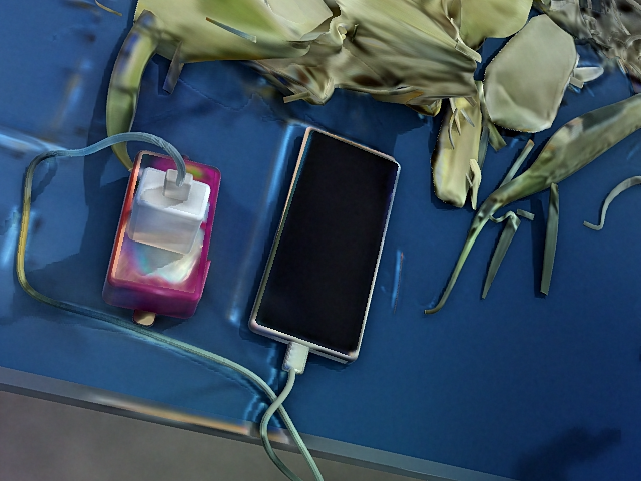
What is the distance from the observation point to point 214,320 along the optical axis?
1.618 feet

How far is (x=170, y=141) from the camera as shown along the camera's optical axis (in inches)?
21.16

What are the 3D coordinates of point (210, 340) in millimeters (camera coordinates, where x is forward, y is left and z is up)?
(487, 72, -66)

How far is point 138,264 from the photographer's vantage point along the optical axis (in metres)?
0.455

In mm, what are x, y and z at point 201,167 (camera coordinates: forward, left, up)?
(495, 80, 49)

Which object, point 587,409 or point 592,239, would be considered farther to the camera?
point 592,239

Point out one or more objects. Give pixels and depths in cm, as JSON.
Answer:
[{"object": "charging cable", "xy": [293, 352], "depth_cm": 49.1}, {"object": "black phone", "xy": [293, 304], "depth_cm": 50.3}, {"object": "long yellow husk", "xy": [449, 164], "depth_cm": 59.1}, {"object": "broad pale husk", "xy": [547, 53], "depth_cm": 66.1}, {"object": "white charger plug", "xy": [178, 213], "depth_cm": 42.0}, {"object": "long green rolled husk", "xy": [576, 136], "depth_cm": 63.0}]

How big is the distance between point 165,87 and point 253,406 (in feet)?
0.797

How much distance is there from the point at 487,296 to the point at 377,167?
0.427 feet

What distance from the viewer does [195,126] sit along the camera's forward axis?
0.549m

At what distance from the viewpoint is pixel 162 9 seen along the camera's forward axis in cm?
56.3

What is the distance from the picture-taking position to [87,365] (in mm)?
456

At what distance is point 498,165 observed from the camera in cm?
62.4

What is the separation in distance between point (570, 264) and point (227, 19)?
0.336m

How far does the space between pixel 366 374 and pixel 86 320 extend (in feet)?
0.623

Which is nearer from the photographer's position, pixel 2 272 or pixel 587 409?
pixel 2 272

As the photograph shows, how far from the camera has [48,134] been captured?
1.674 feet

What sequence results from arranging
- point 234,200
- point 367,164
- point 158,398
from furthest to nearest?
point 367,164
point 234,200
point 158,398
